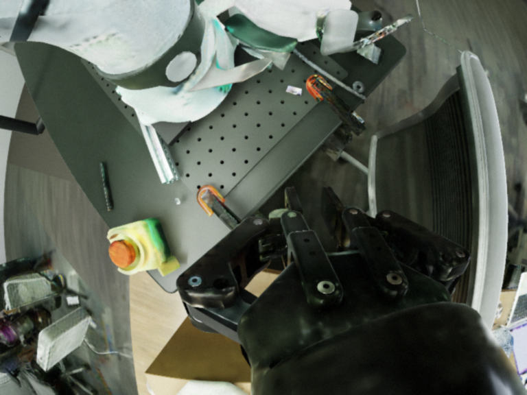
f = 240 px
How far is the pen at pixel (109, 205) in front of your fingers, counting only the direction they point? Tell me briefly. Still 17.7 centimeters.
Straight-line distance, gripper fingertips to the stop button? Tell me briefly. 26.9 centimeters in a straight line.
Determine, in the wrist camera frame, whether the TCP must shift up or down to point straight at the pen. Tell me briefly. Should be down.
Tell me how the hand must move, in its own frame, to be at the spot at pixel (184, 60). Tell me briefly. You'd move 10.5 centimeters left, 10.9 centimeters up and 7.7 centimeters forward.
How far forward must the end effector still travel before its fingertips draw level with the spot at pixel (132, 134)? Tell me briefly. 23.0 centimeters ahead.
Straight-line distance, gripper fingertips to the spot at pixel (449, 161)? Tell me briefly. Around 40.2 centimeters, I'd say.
